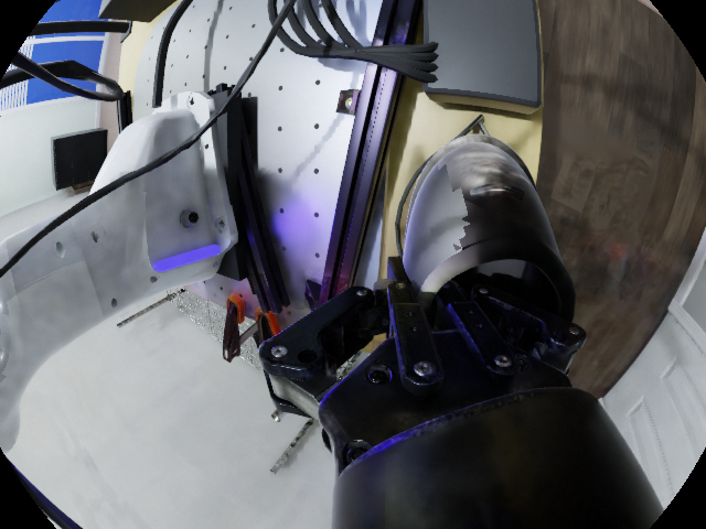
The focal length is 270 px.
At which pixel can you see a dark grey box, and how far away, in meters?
[505,66], 0.121 meters

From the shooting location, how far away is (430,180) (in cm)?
13.2

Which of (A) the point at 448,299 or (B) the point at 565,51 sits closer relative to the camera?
(A) the point at 448,299

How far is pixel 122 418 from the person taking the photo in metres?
0.606

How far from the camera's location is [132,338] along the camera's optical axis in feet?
2.978

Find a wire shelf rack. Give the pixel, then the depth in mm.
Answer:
(158, 303), 1055 mm

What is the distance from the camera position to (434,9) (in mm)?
120

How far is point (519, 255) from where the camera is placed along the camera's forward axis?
77 millimetres

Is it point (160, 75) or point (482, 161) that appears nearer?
point (482, 161)

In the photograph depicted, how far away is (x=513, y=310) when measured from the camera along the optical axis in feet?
0.343

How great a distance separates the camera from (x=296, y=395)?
3.16 inches

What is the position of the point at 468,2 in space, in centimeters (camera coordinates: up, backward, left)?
(17.2, -10.9, -7.6)

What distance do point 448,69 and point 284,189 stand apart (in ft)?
0.586

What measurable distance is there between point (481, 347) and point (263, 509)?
0.872 metres

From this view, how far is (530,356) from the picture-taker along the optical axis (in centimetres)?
7.9

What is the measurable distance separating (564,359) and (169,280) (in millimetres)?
296

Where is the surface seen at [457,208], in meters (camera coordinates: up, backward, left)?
(0.022, -0.101, -0.041)

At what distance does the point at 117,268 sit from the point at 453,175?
0.814 feet

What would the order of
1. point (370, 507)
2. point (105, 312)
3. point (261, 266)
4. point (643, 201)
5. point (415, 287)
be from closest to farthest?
point (370, 507), point (415, 287), point (105, 312), point (261, 266), point (643, 201)
